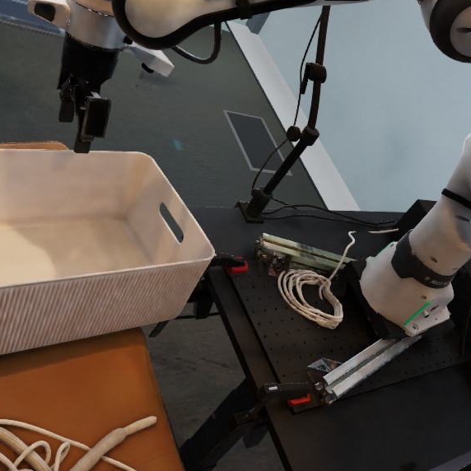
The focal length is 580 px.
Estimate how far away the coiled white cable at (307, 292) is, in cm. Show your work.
Real size: about 14.1 cm
Edges: (279, 276), (343, 313)
Apparent size = sqrt((343 - 279)^2 + (313 - 276)^2) = 74 px
Distance = focal length * real size / apparent size = 580 * 14.1 / 74 = 110.5 cm
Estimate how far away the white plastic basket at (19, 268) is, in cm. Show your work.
Real size: about 32.7 cm
Edges: (45, 149), (82, 338)
Apparent size = sqrt((82 - 45)^2 + (338 - 149)^2) = 193 px
Distance = focal length * real size / apparent size = 580 * 32.7 / 193 = 98.3 cm
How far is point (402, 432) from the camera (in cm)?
102.2
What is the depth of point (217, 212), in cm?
117.8
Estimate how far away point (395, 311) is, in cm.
109.4
